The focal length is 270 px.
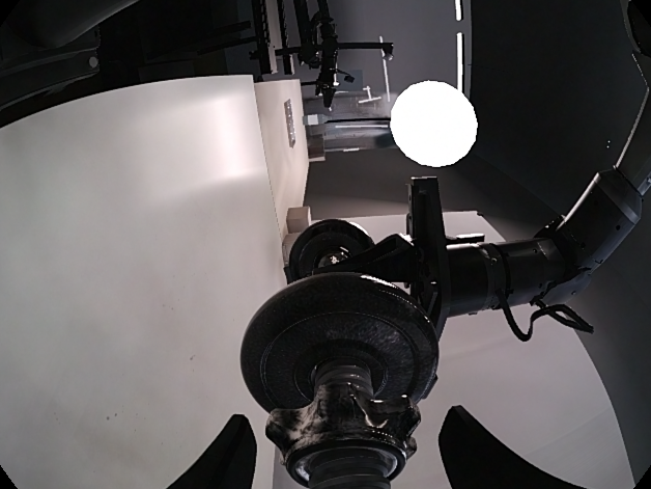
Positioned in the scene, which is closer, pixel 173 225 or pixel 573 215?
pixel 573 215

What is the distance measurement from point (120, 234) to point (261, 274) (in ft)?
1.49

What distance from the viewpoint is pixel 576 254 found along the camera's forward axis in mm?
158

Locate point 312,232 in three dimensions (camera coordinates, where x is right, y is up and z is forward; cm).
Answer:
(-1.2, 1.2, 25.9)

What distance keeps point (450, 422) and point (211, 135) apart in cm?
44.9

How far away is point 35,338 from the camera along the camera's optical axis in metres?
0.09

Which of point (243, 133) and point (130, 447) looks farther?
point (243, 133)

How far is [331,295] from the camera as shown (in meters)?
0.10

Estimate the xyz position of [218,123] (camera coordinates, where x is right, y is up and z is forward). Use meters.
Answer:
(-0.182, 0.207, 0.404)

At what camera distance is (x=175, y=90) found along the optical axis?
0.26m

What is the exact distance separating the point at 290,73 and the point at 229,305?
1.31m

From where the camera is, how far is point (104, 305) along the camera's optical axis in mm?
159

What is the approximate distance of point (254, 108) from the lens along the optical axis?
623 millimetres

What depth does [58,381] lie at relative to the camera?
97 mm

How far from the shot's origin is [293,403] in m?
0.12

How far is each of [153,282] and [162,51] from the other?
1044 mm

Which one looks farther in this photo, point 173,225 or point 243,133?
point 243,133
